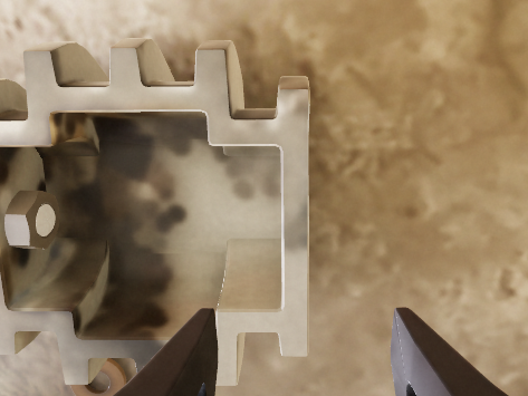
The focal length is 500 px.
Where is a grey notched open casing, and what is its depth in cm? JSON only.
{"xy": [185, 189], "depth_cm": 17.1}
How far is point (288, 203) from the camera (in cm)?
13.9
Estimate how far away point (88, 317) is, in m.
0.159
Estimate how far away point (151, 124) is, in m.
0.163
